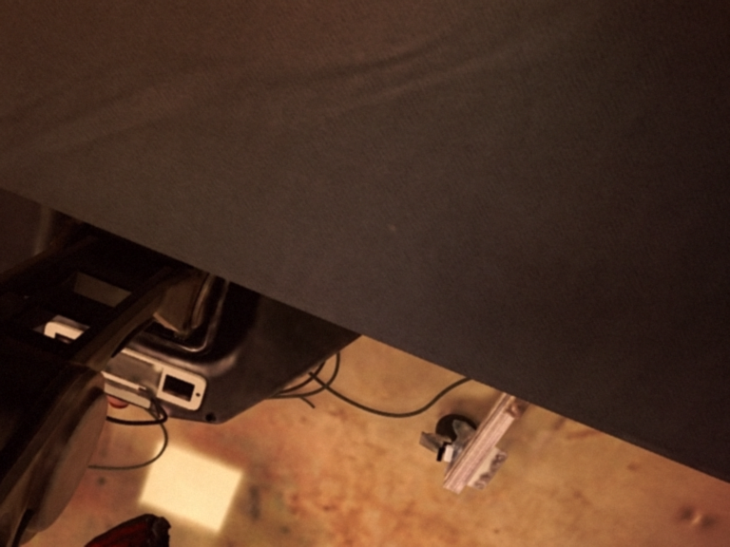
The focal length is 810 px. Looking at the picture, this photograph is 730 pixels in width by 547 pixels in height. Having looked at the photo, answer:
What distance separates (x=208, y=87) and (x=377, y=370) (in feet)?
3.943

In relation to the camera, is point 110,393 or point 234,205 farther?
point 110,393

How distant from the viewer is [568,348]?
0.248m

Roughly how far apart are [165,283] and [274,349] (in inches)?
8.89

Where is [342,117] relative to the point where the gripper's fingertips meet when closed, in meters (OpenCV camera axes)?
(-0.017, -0.081, 0.125)

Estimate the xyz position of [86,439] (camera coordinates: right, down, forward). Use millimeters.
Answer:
(-193, 115, 560)

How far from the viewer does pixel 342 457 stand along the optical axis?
152.3cm

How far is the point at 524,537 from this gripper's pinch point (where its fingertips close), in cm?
155.4

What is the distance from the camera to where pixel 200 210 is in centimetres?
24.5

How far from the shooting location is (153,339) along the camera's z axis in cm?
102.3

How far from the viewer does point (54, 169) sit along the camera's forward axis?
0.808 ft

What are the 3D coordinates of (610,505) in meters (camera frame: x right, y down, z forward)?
(0.447, 0.423, 1.471)

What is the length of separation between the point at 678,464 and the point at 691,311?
4.220 feet

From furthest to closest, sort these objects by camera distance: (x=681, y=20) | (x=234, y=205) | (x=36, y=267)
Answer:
(x=36, y=267) > (x=234, y=205) > (x=681, y=20)

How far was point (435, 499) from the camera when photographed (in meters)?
1.539

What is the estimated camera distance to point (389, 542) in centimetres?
162.2

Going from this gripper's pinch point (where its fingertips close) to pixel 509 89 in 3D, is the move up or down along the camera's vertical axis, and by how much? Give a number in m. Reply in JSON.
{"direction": "up", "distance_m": 0.086}

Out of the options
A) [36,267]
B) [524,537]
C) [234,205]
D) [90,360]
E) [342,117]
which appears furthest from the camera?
[524,537]

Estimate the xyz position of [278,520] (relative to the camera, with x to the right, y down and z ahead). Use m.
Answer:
(-0.177, 0.504, 1.644)

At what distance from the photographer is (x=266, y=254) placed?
0.817 ft

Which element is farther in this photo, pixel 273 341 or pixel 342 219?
pixel 273 341

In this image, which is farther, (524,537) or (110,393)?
(524,537)

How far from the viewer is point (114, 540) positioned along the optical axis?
9.3cm

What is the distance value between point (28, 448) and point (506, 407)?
85.5cm

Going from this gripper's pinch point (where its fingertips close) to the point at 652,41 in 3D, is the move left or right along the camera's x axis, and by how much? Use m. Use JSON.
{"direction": "right", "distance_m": 0.060}

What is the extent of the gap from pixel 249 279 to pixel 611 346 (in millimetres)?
113

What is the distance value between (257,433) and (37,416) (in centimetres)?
104.1
